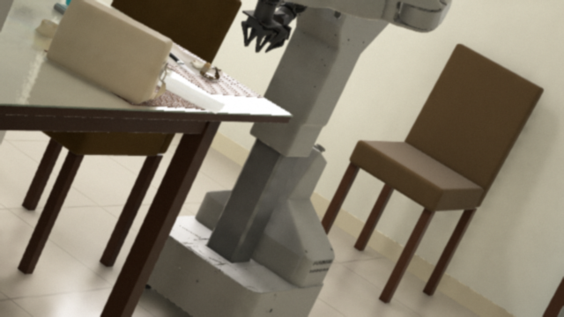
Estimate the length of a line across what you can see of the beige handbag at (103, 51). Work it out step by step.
Physical span ~ 19.6 cm
Opposite edges: (89, 80), (123, 14)
Apparent span = sqrt((123 - 89)**2 + (80 - 14)**2) = 74 px
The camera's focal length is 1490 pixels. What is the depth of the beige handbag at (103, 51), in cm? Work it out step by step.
Distance = focal length * physical span / apparent span = 1490 * 19.6 / 74 = 394.6 cm
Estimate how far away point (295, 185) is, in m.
5.109
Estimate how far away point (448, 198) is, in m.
6.056
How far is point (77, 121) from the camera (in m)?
3.742
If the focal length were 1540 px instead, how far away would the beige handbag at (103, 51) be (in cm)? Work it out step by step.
Distance = focal length * physical span / apparent span = 1540 * 19.6 / 74 = 407.9 cm
